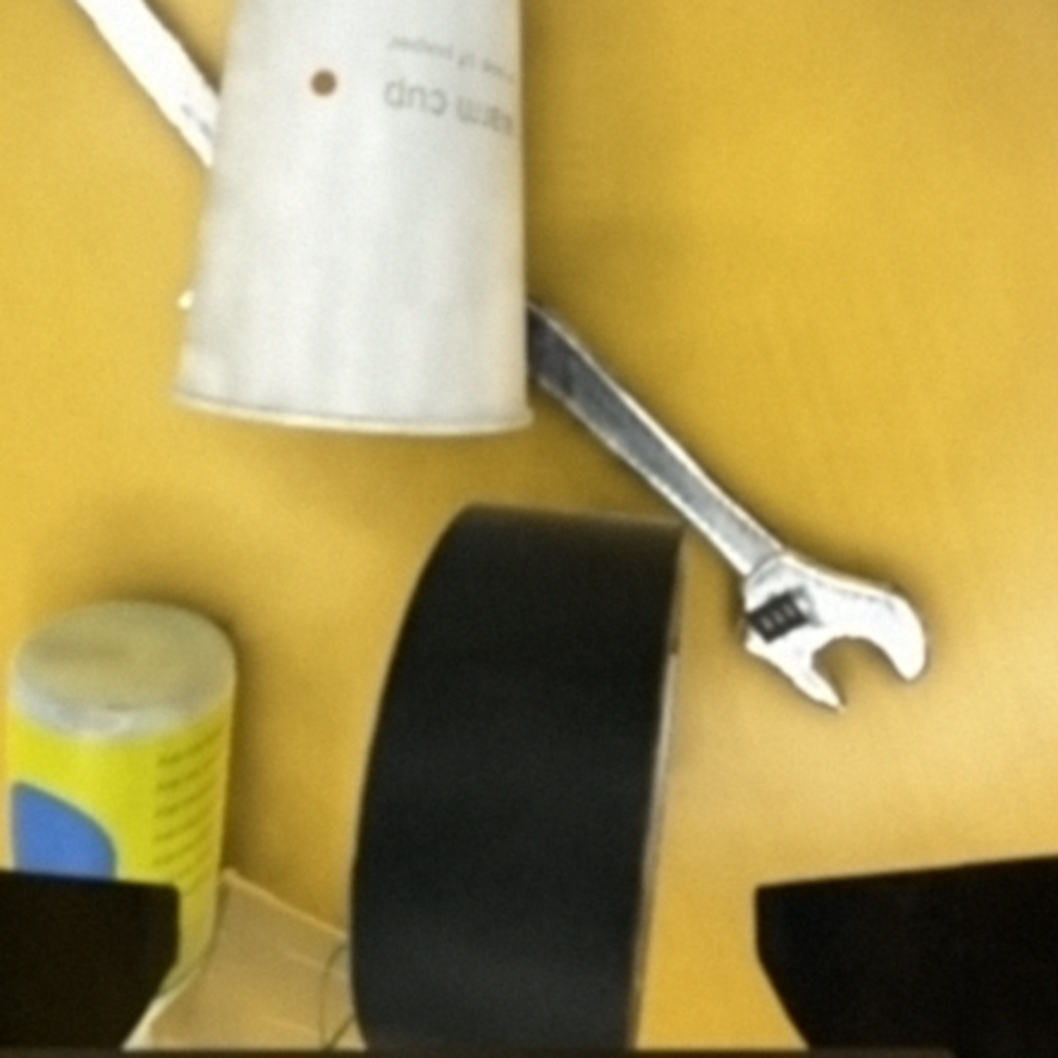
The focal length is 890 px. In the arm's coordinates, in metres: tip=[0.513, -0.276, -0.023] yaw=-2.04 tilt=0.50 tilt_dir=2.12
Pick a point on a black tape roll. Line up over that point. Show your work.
Black tape roll: pixel (531, 798)
Spot straight below the gripper: (490, 852)
Gap right in the picture: about 0.006 m
Gap up in the picture: about 0.009 m
Picture right, in the arm's axes = (cos(yaw), sin(yaw)) = (cos(-2.04), sin(-2.04)) = (-0.452, -0.892)
Picture up, in the arm's axes = (-sin(yaw), cos(yaw)) = (0.892, -0.452)
Move = gap right * picture right + gap up * picture up = 0.006 * (-0.452, -0.892) + 0.009 * (0.892, -0.452) = (0.005, -0.009) m
New position = tip + move = (0.513, -0.276) + (0.005, -0.009) = (0.518, -0.285) m
Length of the move = sqrt(0.005^2 + (-0.009)^2) = 0.010 m
Lined up before moving (within 0.02 m)? 0.010 < 0.02, so yes
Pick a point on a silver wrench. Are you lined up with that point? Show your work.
Silver wrench: pixel (774, 576)
Spot straight below the gripper: (490, 852)
Gap right in the picture: about 0.048 m
Gap up in the picture: about 0.010 m
Picture right, in the arm's axes = (cos(yaw), sin(yaw)) = (cos(-2.04), sin(-2.04)) = (-0.452, -0.892)
Picture up, in the arm's axes = (-sin(yaw), cos(yaw)) = (0.892, -0.452)
Move = gap right * picture right + gap up * picture up = 0.048 * (-0.452, -0.892) + 0.010 * (0.892, -0.452) = (-0.013, -0.047) m
New position = tip + move = (0.513, -0.276) + (-0.013, -0.047) = (0.500, -0.323) m
Length of the move = sqrt((-0.013)^2 + (-0.047)^2) = 0.049 m
Lined up (within 0.02 m)? 0.049 >= 0.02, so no
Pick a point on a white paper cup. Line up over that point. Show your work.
White paper cup: pixel (388, 304)
Spot straight below the gripper: (490, 852)
Gap right in the picture: about -0.034 m
Gap up in the picture: about 0.083 m
Picture right, in the arm's axes = (cos(yaw), sin(yaw)) = (cos(-2.04), sin(-2.04)) = (-0.452, -0.892)
Picture up, in the arm's axes = (-sin(yaw), cos(yaw)) = (0.892, -0.452)
Move = gap right * picture right + gap up * picture up = -0.034 * (-0.452, -0.892) + 0.083 * (0.892, -0.452) = (0.089, -0.007) m
New position = tip + move = (0.513, -0.276) + (0.089, -0.007) = (0.602, -0.283) m
Length of the move = sqrt(0.089^2 + (-0.007)^2) = 0.089 m
Lined up before moving (within 0.02 m)? 0.089 >= 0.02, so no
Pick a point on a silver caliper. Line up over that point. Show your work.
Silver caliper: pixel (182, 94)
Spot straight below the gripper: (490, 852)
Gap right in the picture: about -0.119 m
Gap up in the picture: about 0.131 m
Picture right, in the arm's axes = (cos(yaw), sin(yaw)) = (cos(-2.04), sin(-2.04)) = (-0.452, -0.892)
Picture up, in the arm's axes = (-sin(yaw), cos(yaw)) = (0.892, -0.452)
Move = gap right * picture right + gap up * picture up = -0.119 * (-0.452, -0.892) + 0.131 * (0.892, -0.452) = (0.171, 0.047) m
New position = tip + move = (0.513, -0.276) + (0.171, 0.047) = (0.684, -0.229) m
Length of the move = sqrt(0.171^2 + 0.047^2) = 0.177 m
Lined up before moving (within 0.02 m)? 0.177 >= 0.02, so no
